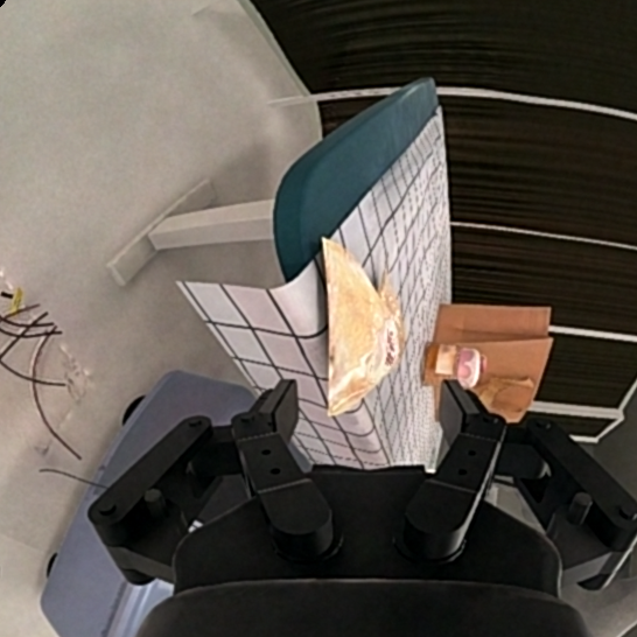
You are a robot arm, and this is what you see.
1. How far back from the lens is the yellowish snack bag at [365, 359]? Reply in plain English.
8.6 in or so.
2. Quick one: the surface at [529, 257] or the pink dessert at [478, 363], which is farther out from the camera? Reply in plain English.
Probably the surface at [529, 257].
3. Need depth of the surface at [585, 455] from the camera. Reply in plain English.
2.7 in from the camera.
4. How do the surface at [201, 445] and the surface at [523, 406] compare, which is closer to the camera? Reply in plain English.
The surface at [201, 445], it seems.
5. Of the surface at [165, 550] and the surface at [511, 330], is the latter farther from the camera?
yes
